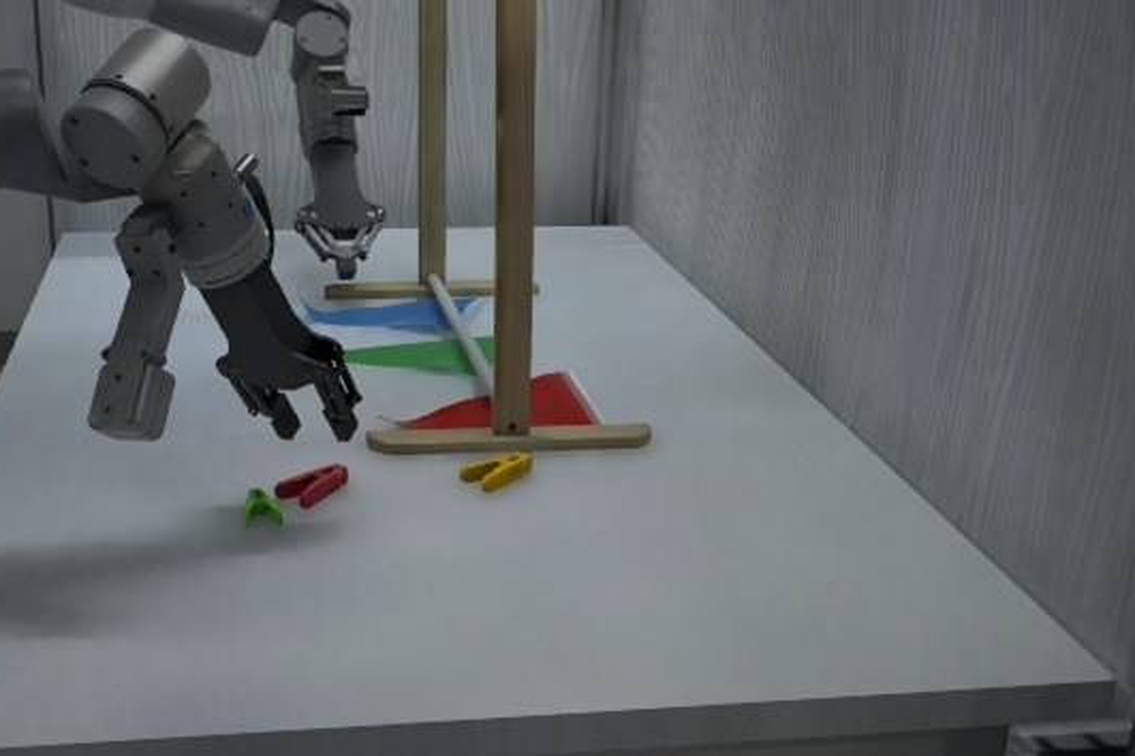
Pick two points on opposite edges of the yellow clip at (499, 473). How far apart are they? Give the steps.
Real span ≈ 5.3 cm
Edge pixels: (464, 482), (531, 465)
Apparent span = √((531 - 464)² + (482 - 465)²) = 69 px
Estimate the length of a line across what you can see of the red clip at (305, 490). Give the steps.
Real span ≈ 5.4 cm
Edge pixels: (280, 499), (348, 476)
Apparent span = √((348 - 280)² + (499 - 476)²) = 72 px
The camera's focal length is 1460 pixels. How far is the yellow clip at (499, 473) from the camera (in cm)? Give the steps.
Distance = focal length × real span / apparent span = 1460 × 5.3 / 69 = 112.1 cm
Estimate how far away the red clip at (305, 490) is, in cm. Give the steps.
Distance = focal length × real span / apparent span = 1460 × 5.4 / 72 = 109.5 cm
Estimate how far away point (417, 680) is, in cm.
81.3
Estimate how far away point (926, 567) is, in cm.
95.9
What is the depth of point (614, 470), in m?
1.099
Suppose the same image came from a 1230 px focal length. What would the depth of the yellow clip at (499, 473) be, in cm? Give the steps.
Distance = focal length × real span / apparent span = 1230 × 5.3 / 69 = 94.5 cm
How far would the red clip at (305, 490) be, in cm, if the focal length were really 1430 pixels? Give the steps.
Distance = focal length × real span / apparent span = 1430 × 5.4 / 72 = 107.3 cm
